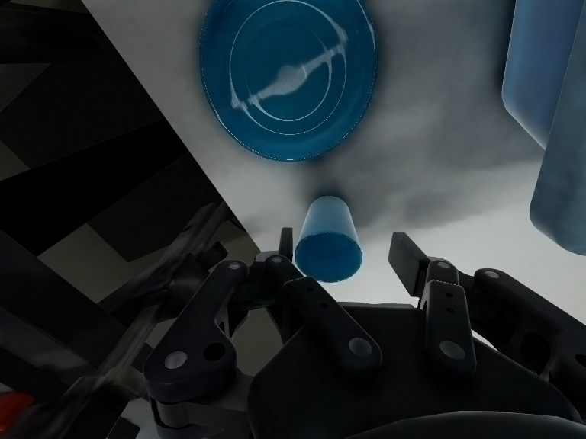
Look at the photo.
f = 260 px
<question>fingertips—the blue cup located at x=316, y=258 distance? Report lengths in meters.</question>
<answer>Approx. 0.024 m</answer>
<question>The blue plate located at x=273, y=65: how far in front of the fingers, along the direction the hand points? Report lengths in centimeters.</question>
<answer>Approx. 1.9 cm</answer>
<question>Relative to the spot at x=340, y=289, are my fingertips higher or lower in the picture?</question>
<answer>Higher</answer>
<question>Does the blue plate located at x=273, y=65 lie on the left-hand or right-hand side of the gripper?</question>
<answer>Left</answer>
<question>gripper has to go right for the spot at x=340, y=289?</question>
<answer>Yes</answer>
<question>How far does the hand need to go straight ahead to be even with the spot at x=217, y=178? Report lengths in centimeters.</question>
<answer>Approx. 4.2 cm</answer>
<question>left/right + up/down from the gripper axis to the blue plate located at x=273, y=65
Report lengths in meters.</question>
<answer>Left by 0.042 m, then up by 0.101 m</answer>
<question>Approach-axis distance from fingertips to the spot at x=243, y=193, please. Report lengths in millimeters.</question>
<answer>Approx. 42 mm</answer>
